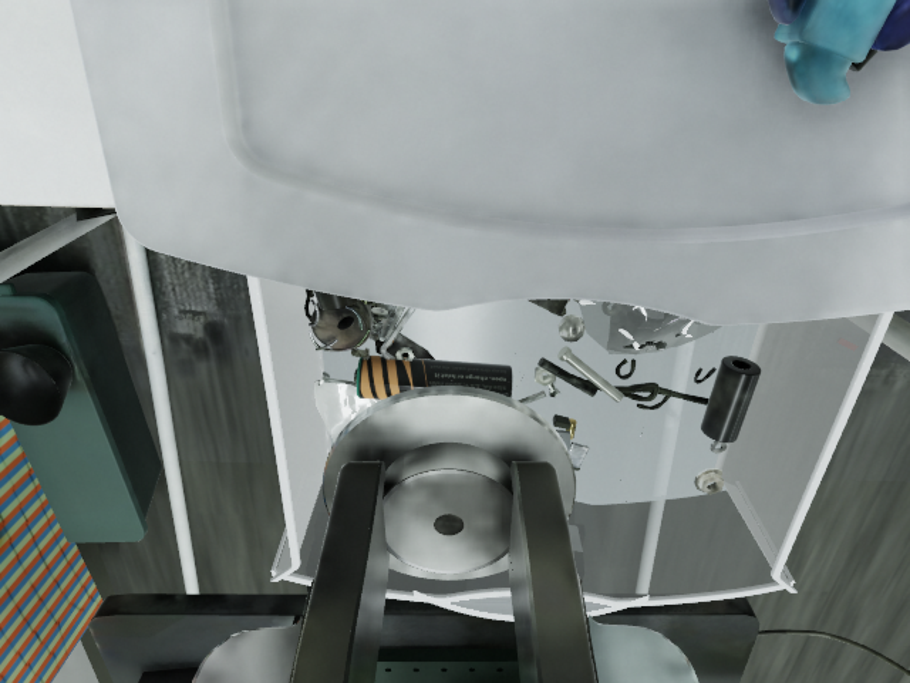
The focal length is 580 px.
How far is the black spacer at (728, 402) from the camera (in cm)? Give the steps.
Real size ≈ 2.9 cm
Edges: (716, 441), (743, 358)
Size in pixels = √((743 − 716)² + (441 − 358)²) = 87 px
Depth = focal length × real size ÷ size in pixels = 580 × 2.9 ÷ 87 = 19.3 cm
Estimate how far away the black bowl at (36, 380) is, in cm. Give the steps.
Real size ≈ 14.9 cm
Edges: (36, 344), (36, 425)
Size in pixels = 425 − 344 = 81 px
Depth = focal length × real size ÷ size in pixels = 580 × 14.9 ÷ 81 = 106.7 cm
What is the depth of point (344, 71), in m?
0.099
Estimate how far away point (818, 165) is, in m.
0.106
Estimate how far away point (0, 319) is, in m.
1.045
